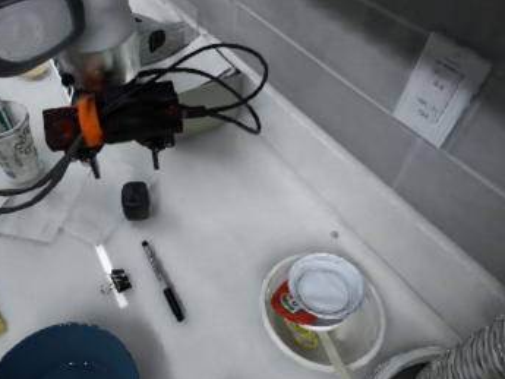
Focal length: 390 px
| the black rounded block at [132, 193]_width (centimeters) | 4.4 |
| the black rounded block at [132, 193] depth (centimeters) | 61.0 |
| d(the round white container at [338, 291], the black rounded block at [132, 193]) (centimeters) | 32.9 |
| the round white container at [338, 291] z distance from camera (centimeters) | 50.1 |
